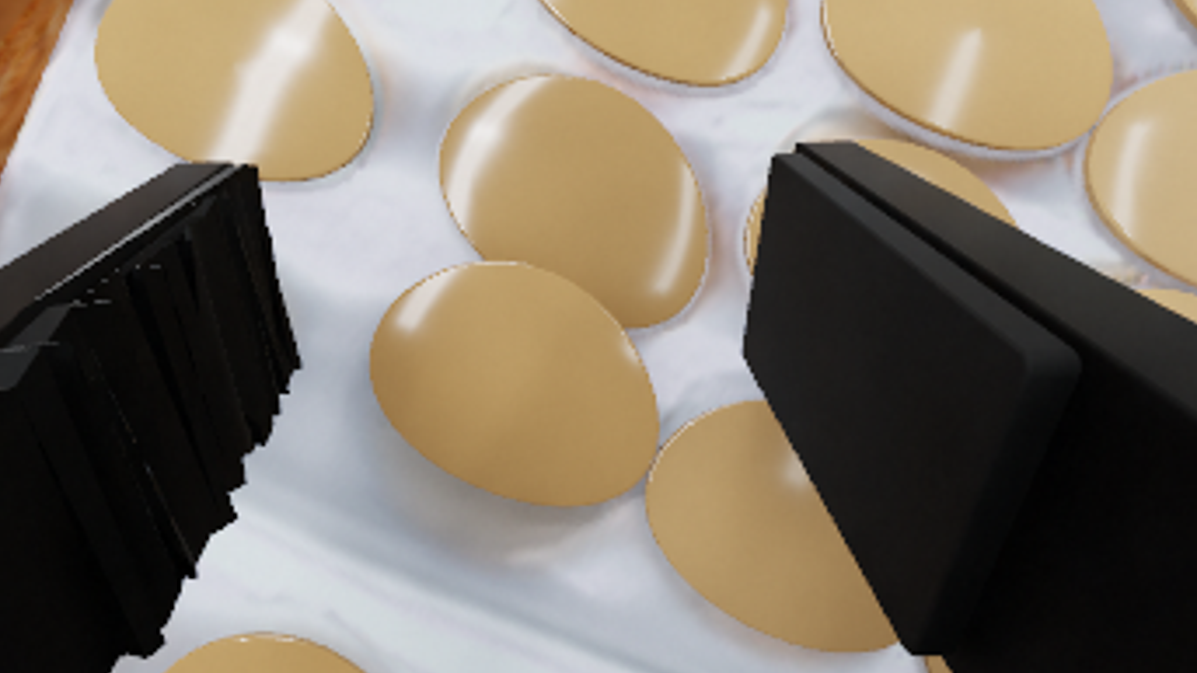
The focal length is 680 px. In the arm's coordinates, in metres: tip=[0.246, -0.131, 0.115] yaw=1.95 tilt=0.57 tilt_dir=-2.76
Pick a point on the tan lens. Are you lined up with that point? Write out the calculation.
Tan lens: pixel (574, 427)
Going straight down, the gripper lands at: (518, 291)
Error right in the image ≈ 0.007 m
Error up in the image ≈ -0.022 m
Image right, in the arm's axes = (cos(yaw), sin(yaw)) = (cos(1.95), sin(1.95)) = (-0.370, 0.929)
Image up, in the arm's axes = (-sin(yaw), cos(yaw)) = (-0.929, -0.370)
Move = error right * image right + error up * image up = 0.007 * (-0.370, 0.929) + (-0.022) * (-0.929, -0.370) = (0.018, 0.015) m
New position = tip + move = (0.246, -0.131) + (0.018, 0.015) = (0.264, -0.116) m
Length of the move = sqrt(0.018^2 + 0.015^2) = 0.023 m
Lined up (within 0.02 m)? 0.023 >= 0.02, so no
